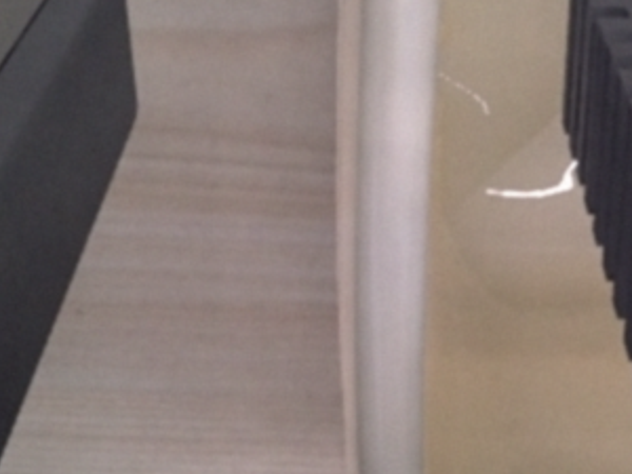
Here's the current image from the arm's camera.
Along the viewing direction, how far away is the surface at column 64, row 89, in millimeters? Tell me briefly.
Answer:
The distance from the camera to the surface at column 64, row 89 is 74 mm.
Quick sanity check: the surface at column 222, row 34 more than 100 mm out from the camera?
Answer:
yep
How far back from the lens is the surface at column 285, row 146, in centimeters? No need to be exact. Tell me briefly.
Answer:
The camera sees the surface at column 285, row 146 at a depth of 30 cm.
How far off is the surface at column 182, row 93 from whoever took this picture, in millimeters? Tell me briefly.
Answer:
The range from the camera to the surface at column 182, row 93 is 296 mm.
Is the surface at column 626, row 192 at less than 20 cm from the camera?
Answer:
yep
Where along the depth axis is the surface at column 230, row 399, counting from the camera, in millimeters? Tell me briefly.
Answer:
The surface at column 230, row 399 sits 328 mm from the camera.
